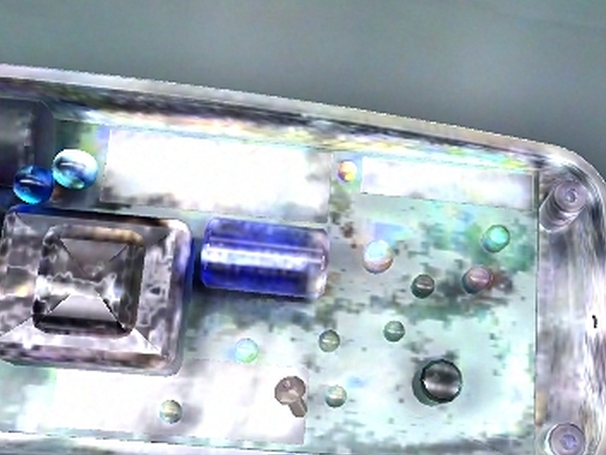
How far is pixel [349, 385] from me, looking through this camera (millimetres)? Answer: 161
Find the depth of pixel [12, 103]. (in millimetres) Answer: 157
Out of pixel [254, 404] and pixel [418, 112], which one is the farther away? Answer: pixel [418, 112]
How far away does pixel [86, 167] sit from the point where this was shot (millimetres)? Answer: 155
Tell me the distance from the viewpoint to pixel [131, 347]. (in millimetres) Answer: 145
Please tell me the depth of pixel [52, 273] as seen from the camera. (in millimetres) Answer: 146
